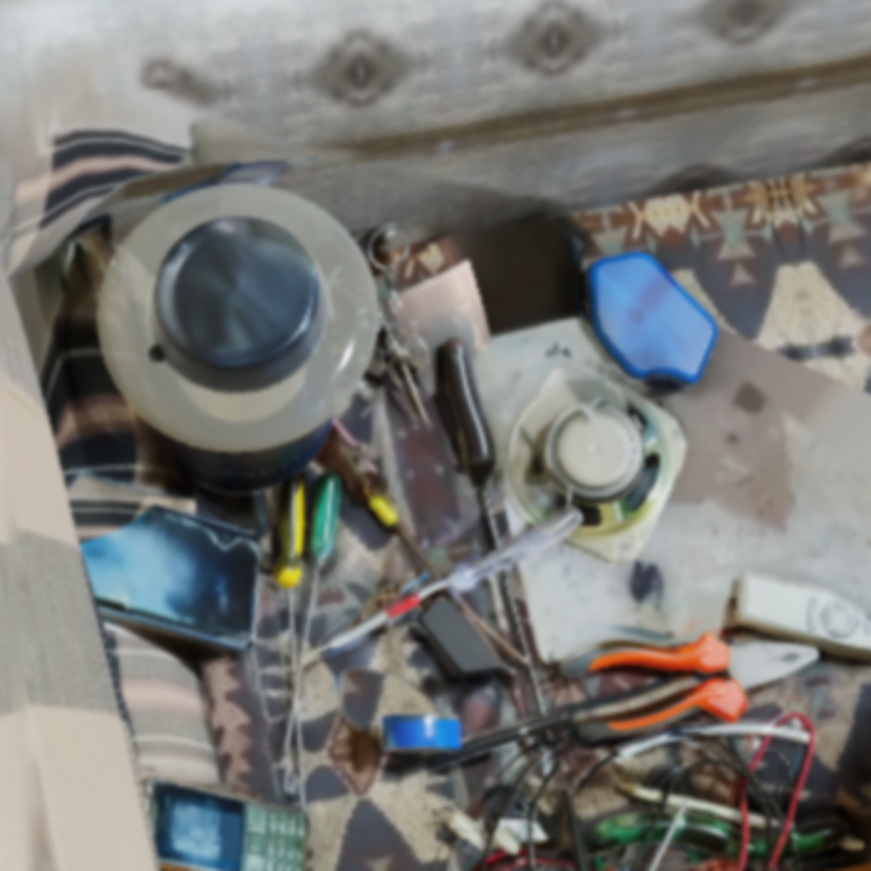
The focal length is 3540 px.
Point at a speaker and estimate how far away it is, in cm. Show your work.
Pixel: (599, 430)
Edges: (514, 424), (667, 501)
Apparent size = sqrt((667 - 514)**2 + (501 - 424)**2) = 171 px
Actual size ~ 10.5 cm
Depth = focal length * actual size / apparent size = 3540 * 10.5 / 171 = 217.4 cm
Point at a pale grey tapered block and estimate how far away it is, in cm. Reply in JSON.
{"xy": [780, 606], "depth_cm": 214.2}
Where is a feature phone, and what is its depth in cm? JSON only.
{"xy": [179, 830], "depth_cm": 204.4}
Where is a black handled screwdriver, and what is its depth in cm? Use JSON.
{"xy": [477, 425], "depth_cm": 215.8}
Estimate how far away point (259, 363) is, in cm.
195.9
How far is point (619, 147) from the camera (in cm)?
213.7
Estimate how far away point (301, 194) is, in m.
2.095
